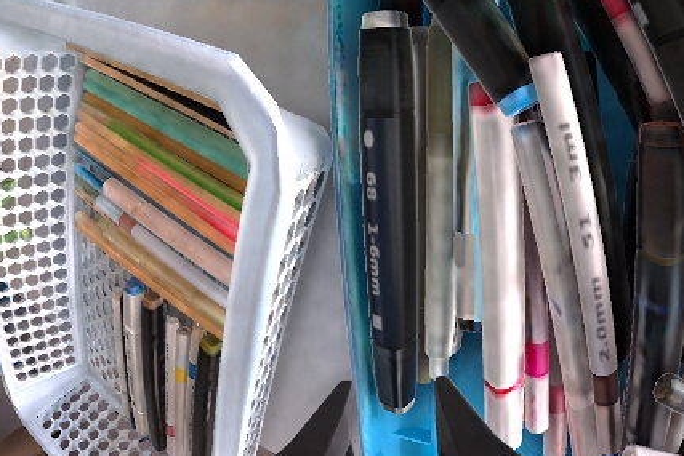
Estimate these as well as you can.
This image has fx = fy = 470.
Determine the physical width of the thick black marker at pixel (388, 133). [centimetres]
=> 1.9 cm
Depth to the thick black marker at pixel (388, 133), please.
1. 14.2 cm
2. 24.2 cm
3. 8.3 cm
4. 4.9 cm
=> 1.
Is the white basket at pixel (274, 204) nearer to the camera than the white marker at pixel (498, 232), or the other way round?
1. the white basket
2. the white marker
=> 1.
